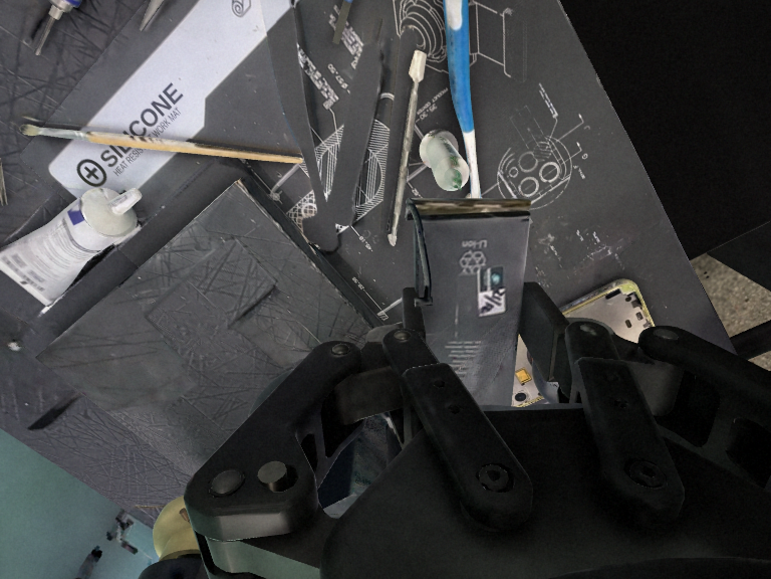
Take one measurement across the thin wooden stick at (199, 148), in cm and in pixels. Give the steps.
Physical size ≈ 19.2 cm
Endpoints: (20, 128), (303, 160)
Size in pixels = √((303 − 20)² + (160 − 128)²) = 285 px
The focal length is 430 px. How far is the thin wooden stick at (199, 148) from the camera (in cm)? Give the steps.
Depth = focal length × physical size ÷ size in pixels = 430 × 19.2 ÷ 285 = 29.0 cm
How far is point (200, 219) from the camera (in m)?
0.30
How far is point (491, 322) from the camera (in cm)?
16.5
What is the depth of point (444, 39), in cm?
26.9
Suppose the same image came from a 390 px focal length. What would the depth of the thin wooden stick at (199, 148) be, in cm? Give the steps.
Depth = focal length × physical size ÷ size in pixels = 390 × 19.2 ÷ 285 = 26.3 cm
